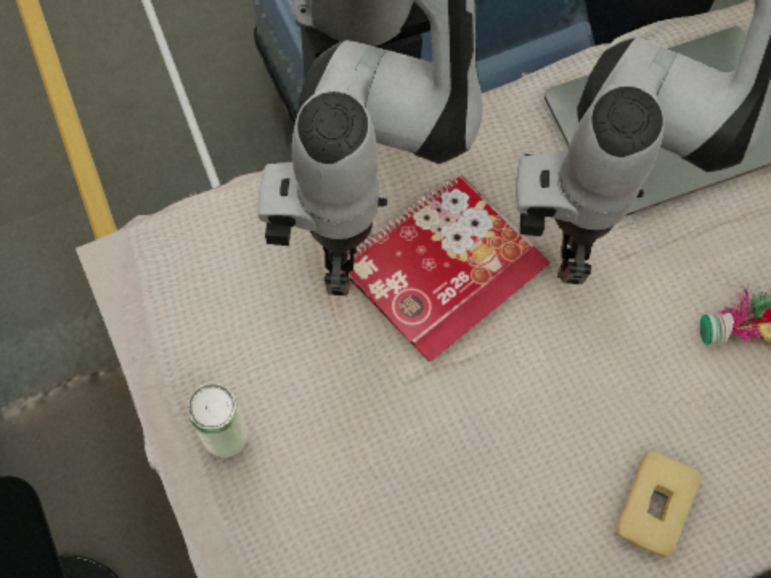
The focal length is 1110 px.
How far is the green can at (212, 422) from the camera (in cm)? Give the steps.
Physical size: about 5.3 cm
Endpoints: (196, 431), (239, 409)
Apparent size = sqrt((239 - 196)^2 + (431 - 409)^2) = 48 px
Depth = focal length * physical size / apparent size = 1110 * 5.3 / 48 = 122.6 cm
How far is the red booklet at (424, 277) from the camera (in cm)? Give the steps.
Physical size: about 20.8 cm
Endpoints: (382, 313), (501, 215)
Apparent size = sqrt((501 - 382)^2 + (313 - 215)^2) = 154 px
Depth = focal length * physical size / apparent size = 1110 * 20.8 / 154 = 149.9 cm
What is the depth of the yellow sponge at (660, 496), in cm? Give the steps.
Physical size: about 11.2 cm
Endpoints: (640, 548), (675, 461)
Apparent size = sqrt((675 - 640)^2 + (548 - 461)^2) = 94 px
Depth = focal length * physical size / apparent size = 1110 * 11.2 / 94 = 132.3 cm
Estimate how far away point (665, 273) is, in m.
1.442
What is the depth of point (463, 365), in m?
1.395
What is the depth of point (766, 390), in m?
1.388
